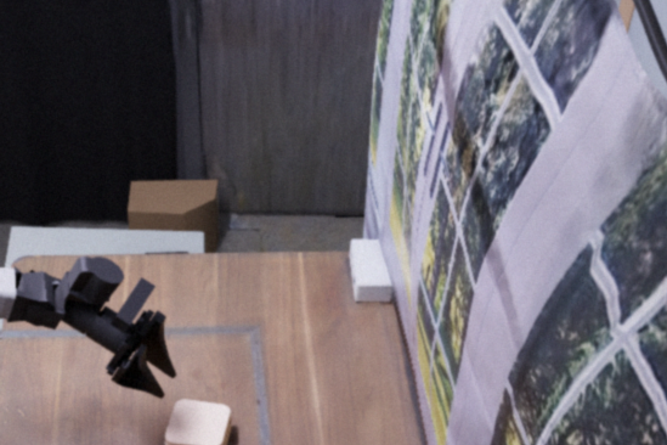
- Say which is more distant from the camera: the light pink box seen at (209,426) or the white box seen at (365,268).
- The white box
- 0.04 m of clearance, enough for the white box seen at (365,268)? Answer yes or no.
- No
